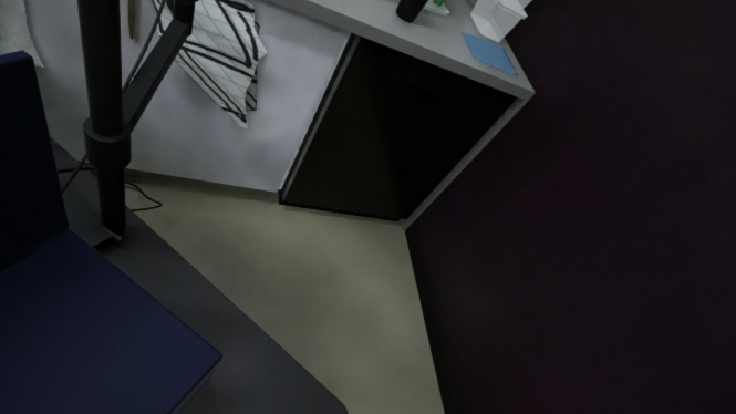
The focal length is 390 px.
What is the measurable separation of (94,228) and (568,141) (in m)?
1.198

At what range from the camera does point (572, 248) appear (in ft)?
3.616

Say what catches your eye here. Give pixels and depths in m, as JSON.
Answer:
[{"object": "food tub", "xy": [487, 11], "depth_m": 1.369}, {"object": "blue cloth", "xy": [503, 62], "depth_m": 1.329}, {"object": "dishwasher", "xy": [427, 111], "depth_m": 1.341}]

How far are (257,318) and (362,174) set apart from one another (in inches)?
26.55

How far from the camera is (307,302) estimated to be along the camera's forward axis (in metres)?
1.520

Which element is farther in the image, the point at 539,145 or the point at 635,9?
the point at 539,145

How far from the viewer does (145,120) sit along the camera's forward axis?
1250mm

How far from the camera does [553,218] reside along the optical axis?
1.177 meters

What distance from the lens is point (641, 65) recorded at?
3.280 feet

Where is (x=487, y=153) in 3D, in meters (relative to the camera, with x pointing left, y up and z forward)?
(-0.473, 0.211, 1.499)

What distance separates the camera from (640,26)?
1019mm

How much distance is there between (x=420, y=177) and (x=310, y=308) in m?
0.699

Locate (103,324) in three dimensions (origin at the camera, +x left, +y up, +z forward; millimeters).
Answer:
(261, -117, 396)

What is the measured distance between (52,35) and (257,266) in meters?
0.900

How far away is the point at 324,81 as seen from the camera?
3.975 ft

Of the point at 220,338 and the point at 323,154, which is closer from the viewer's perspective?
the point at 220,338

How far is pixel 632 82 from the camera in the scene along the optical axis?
101.5 centimetres
